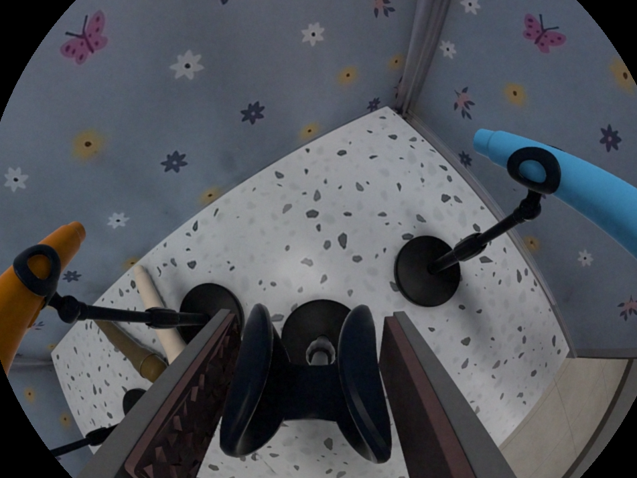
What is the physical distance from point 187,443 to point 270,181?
1.331ft

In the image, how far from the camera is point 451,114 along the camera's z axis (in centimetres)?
39.9

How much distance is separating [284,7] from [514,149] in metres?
0.278

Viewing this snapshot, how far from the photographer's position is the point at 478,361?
0.296 m

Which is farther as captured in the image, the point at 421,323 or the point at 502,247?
the point at 502,247

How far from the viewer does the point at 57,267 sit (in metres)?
0.092

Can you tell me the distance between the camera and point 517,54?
0.623ft

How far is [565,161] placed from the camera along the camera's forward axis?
0.084 m

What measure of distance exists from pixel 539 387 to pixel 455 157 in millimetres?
534

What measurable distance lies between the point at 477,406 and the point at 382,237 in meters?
0.345

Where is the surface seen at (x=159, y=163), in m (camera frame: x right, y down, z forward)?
(-0.216, -0.102, 0.265)

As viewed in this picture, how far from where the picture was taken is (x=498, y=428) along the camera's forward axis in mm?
247

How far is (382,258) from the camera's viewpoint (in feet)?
1.171

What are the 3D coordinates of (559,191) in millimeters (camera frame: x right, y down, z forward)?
(149, -30, 92)

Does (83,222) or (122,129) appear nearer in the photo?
(122,129)

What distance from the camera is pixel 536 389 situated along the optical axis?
25.9 centimetres

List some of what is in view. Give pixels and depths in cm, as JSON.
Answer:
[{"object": "blue microphone", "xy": [583, 186], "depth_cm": 7.2}, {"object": "cream microphone", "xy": [144, 291], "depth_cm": 31.9}, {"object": "brown microphone", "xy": [148, 361], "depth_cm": 27.2}, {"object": "black stand", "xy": [323, 367], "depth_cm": 7.0}]

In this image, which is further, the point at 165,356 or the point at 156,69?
the point at 165,356
